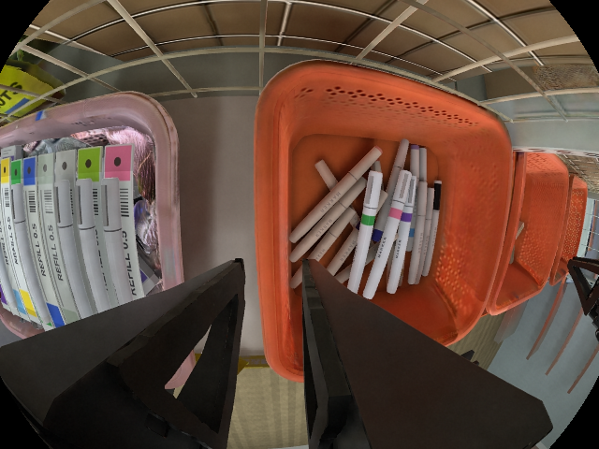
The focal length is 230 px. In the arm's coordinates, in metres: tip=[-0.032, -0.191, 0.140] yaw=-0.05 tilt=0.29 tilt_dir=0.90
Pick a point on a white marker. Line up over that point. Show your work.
White marker: pixel (81, 295)
Where the gripper would land: (267, 234)
Error right in the picture ≈ -0.158 m
Error up in the picture ≈ -0.046 m
Picture right, in the arm's axes = (cos(yaw), sin(yaw)) = (cos(-0.05), sin(-0.05)) = (0.999, -0.050)
Picture up, in the arm's axes = (-sin(yaw), cos(yaw)) = (0.050, 0.999)
Move = error right × picture right + error up × picture up = -0.158 × (0.999, -0.050) + (-0.046) × (0.050, 0.999) = (-0.160, -0.038) m
Target = tip + move = (-0.032, -0.191) + (-0.160, -0.038) = (-0.192, -0.229) m
Length of the move = √((-0.160)² + (-0.038)²) = 0.164 m
Lined up before moving (within 0.02 m)? 0.164 ≥ 0.02, so no
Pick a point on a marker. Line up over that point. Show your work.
Marker: pixel (385, 213)
Where the gripper would land: (267, 234)
Error right in the picture ≈ 0.122 m
Error up in the picture ≈ -0.004 m
Picture right, in the arm's axes = (cos(yaw), sin(yaw)) = (cos(-0.05), sin(-0.05)) = (0.999, -0.050)
Picture up, in the arm's axes = (-sin(yaw), cos(yaw)) = (0.050, 0.999)
Move = error right × picture right + error up × picture up = 0.122 × (0.999, -0.050) + (-0.004) × (0.050, 0.999) = (0.122, -0.010) m
Target = tip + move = (-0.032, -0.191) + (0.122, -0.010) = (0.090, -0.201) m
Length of the move = √(0.122² + (-0.010)²) = 0.122 m
Lined up before moving (within 0.02 m)? 0.122 ≥ 0.02, so no
